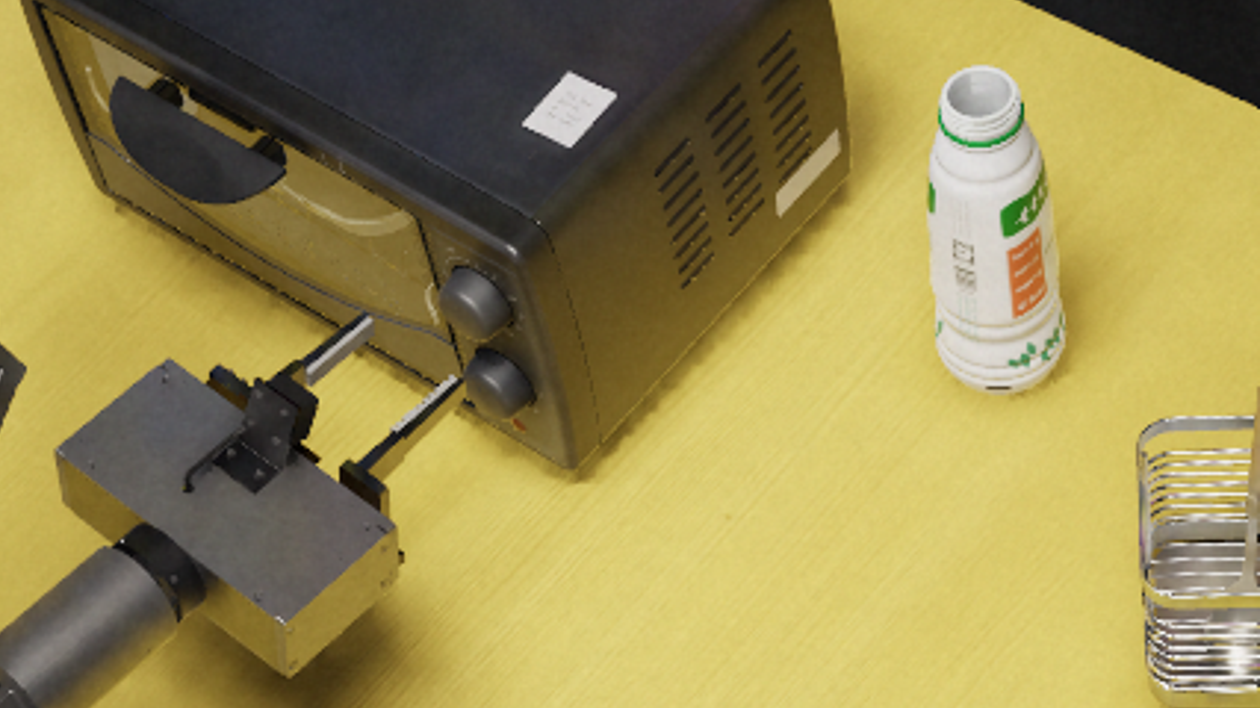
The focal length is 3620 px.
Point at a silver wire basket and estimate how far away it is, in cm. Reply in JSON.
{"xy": [1184, 650], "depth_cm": 169.7}
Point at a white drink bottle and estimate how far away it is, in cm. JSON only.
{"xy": [981, 287], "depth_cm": 175.1}
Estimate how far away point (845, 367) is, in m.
1.846
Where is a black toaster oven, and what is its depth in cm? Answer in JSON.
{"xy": [494, 92], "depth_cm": 173.1}
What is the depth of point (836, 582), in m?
1.766
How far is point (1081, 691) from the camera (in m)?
1.706
